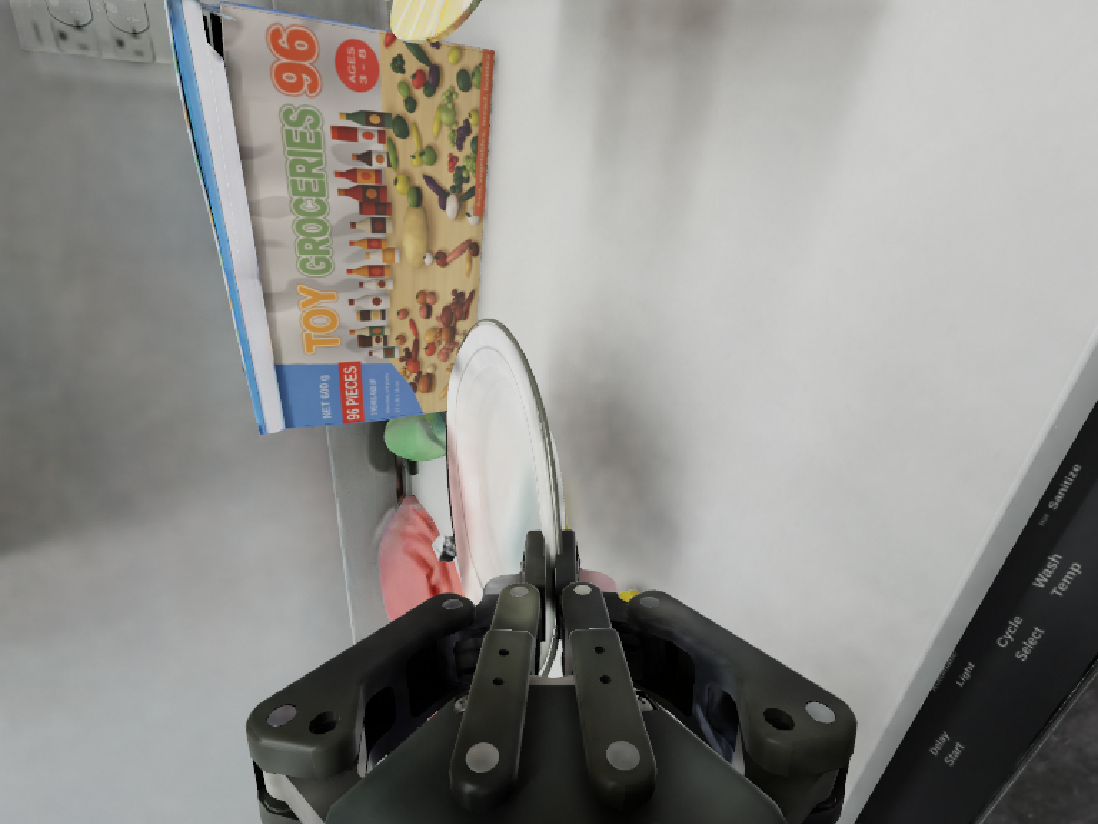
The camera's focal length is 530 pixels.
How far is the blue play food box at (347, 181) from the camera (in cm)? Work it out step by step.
Physical size ≈ 27.6 cm
Edge pixels: (328, 18), (375, 420)
Size in the image = √((375 − 328)² + (420 − 18)²) = 405 px
Depth = focal length × physical size / size in the image = 530 × 27.6 / 405 = 36.1 cm
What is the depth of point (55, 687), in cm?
66.4
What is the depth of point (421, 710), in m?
0.140
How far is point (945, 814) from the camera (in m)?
0.240
